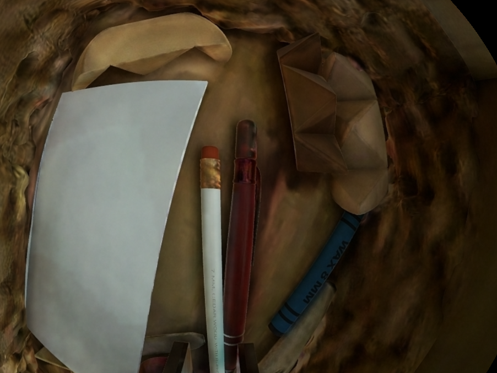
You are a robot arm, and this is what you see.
* **the spot at (x=247, y=97) L-R distance from jaws:** right by 0.6 inches
* **gripper approach offset of the spot at (x=247, y=97):** 0.2 inches
* **the blue crayon at (x=335, y=248) lateral side vs the fingertips:** right
* **sideways and up-down TCP shift to the spot at (x=263, y=185):** right by 0.8 inches; up by 3.1 inches
* **lateral correction for the spot at (x=285, y=319):** right by 1.4 inches
